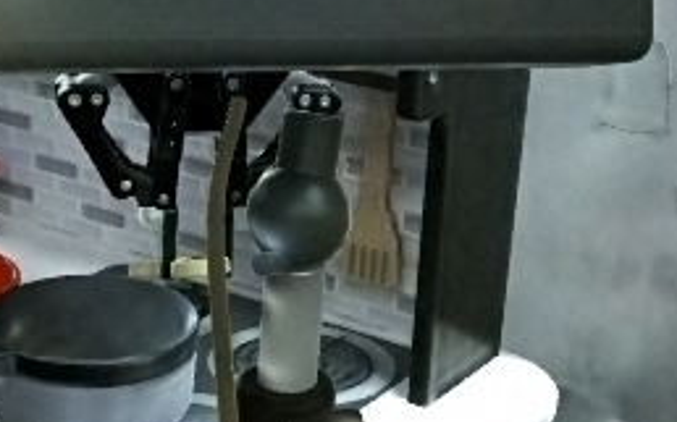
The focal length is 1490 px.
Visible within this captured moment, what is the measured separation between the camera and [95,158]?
693 mm

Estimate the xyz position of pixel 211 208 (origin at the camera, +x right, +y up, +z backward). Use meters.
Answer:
(-0.027, 0.000, -0.317)

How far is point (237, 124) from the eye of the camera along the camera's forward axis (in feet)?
1.094

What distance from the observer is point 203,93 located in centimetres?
69.5

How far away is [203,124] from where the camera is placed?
701mm

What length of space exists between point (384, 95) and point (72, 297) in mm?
229

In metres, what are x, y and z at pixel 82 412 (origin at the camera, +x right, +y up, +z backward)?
(-0.138, -0.109, -0.794)

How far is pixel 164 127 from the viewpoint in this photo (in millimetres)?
690

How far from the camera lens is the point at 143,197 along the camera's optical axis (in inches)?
28.02

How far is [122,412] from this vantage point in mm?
800

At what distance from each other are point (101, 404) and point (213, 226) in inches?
19.77

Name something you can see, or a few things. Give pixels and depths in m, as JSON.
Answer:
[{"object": "grey pot", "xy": [61, 386], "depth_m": 0.787}, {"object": "wooden spatula", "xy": [384, 260], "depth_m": 0.964}]

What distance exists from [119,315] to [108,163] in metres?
0.224

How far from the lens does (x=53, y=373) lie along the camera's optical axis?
0.785 metres

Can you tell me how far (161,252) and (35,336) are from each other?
19.5cm
